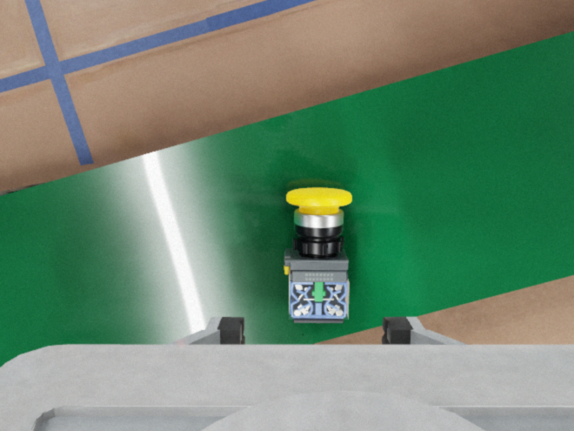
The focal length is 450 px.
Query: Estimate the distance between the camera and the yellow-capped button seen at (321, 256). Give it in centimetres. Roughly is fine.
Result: That's 26 centimeters.
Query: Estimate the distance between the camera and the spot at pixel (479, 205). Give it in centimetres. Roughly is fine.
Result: Roughly 29 centimeters.
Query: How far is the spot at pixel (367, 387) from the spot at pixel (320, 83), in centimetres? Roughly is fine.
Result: About 27 centimeters.
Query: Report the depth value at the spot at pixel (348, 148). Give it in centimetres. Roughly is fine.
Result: Its depth is about 28 centimeters.
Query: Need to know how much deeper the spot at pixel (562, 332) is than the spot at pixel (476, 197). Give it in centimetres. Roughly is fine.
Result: Around 9 centimeters deeper.
